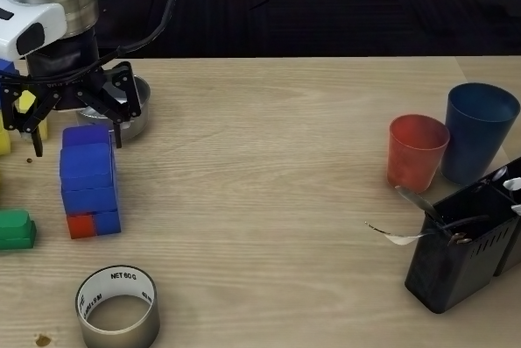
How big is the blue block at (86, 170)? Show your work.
Physical span ≈ 8.3 cm
Opposite edges: (84, 144), (91, 212)
Span in the image = sqrt((91 - 84)^2 + (212 - 144)^2) = 68 px
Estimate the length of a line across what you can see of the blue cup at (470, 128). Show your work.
Physical span ≈ 13.5 cm
Opposite edges: (446, 178), (492, 85)
Span in the image = sqrt((492 - 446)^2 + (178 - 85)^2) = 104 px
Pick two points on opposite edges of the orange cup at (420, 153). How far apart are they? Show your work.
Physical span ≈ 6.6 cm
Opposite edges: (388, 147), (441, 158)
Span in the image = sqrt((441 - 388)^2 + (158 - 147)^2) = 54 px
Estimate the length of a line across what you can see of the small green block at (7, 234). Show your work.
Physical span ≈ 4.8 cm
Opposite edges: (6, 211), (8, 249)
Span in the image = sqrt((8 - 6)^2 + (249 - 211)^2) = 38 px
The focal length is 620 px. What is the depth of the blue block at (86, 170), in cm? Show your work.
Depth = focal length * physical span / span in the image = 620 * 8.3 / 68 = 75.7 cm
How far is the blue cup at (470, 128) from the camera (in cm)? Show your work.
Depth = focal length * physical span / span in the image = 620 * 13.5 / 104 = 80.5 cm
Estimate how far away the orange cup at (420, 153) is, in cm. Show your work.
Depth = focal length * physical span / span in the image = 620 * 6.6 / 54 = 75.8 cm
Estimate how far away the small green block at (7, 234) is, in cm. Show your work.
Depth = focal length * physical span / span in the image = 620 * 4.8 / 38 = 78.3 cm
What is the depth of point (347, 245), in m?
0.765
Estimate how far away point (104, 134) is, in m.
0.815
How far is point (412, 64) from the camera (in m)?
1.075
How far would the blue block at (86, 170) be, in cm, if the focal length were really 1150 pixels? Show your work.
Depth = focal length * physical span / span in the image = 1150 * 8.3 / 68 = 140.4 cm
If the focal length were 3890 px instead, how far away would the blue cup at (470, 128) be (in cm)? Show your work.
Depth = focal length * physical span / span in the image = 3890 * 13.5 / 104 = 505.0 cm
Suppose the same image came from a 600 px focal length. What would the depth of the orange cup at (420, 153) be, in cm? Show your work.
Depth = focal length * physical span / span in the image = 600 * 6.6 / 54 = 73.3 cm
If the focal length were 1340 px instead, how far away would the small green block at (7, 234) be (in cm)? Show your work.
Depth = focal length * physical span / span in the image = 1340 * 4.8 / 38 = 169.3 cm
